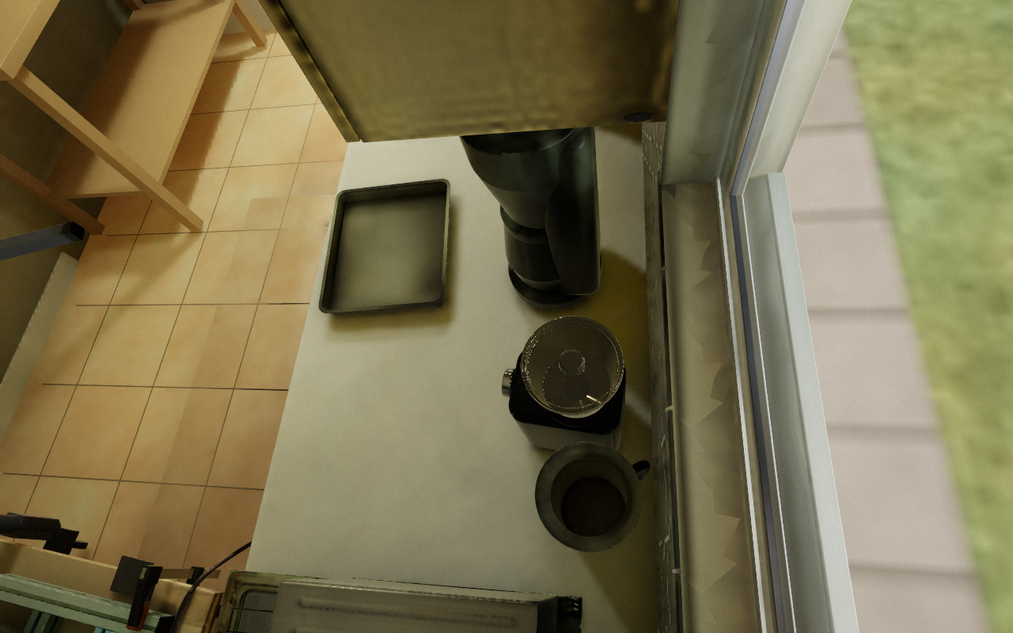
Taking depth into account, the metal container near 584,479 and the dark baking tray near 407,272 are fifty-one centimetres apart.
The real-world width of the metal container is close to thirteen centimetres.
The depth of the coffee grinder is sixty-seven centimetres.
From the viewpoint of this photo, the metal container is eighty-seven centimetres away.
